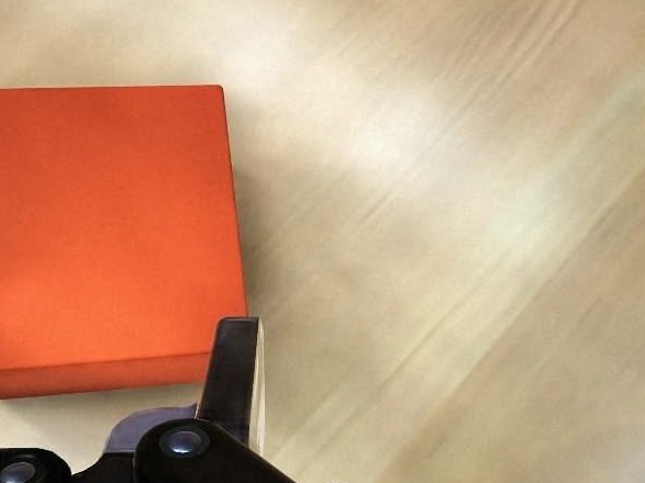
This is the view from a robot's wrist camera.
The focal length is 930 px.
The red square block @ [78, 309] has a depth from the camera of 8.8 in.
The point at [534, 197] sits 12.2 in from the camera.
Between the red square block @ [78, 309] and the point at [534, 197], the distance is 6.2 in.
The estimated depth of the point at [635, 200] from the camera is 12.5 in.
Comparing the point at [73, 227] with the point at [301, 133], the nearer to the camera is the point at [73, 227].
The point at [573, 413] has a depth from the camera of 11.3 in.
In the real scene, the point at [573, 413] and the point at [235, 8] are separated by 6.7 in, point to point.
